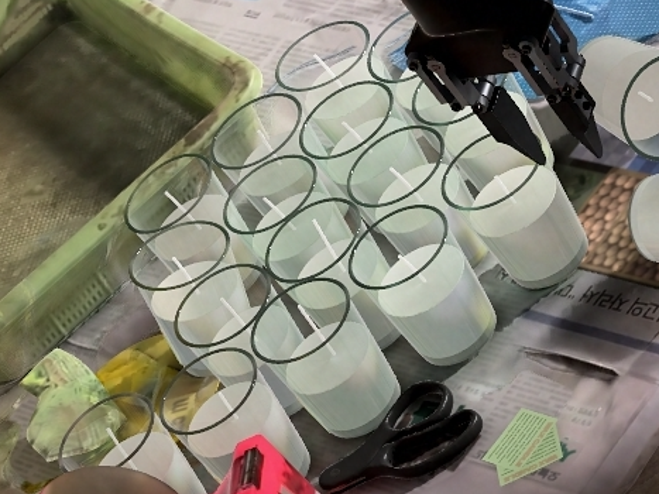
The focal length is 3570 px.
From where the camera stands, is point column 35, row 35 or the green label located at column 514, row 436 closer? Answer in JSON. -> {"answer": "green label located at column 514, row 436"}
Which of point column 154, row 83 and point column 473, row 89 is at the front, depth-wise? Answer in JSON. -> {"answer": "point column 473, row 89"}
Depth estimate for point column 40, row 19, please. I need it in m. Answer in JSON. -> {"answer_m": 2.73}
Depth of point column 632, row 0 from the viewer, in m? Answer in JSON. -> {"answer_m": 2.40}
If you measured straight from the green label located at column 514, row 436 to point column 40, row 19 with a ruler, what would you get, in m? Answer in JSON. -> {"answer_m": 0.73}
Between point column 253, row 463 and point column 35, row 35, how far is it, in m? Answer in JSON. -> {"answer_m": 0.71}
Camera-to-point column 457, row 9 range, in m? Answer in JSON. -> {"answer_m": 1.99}
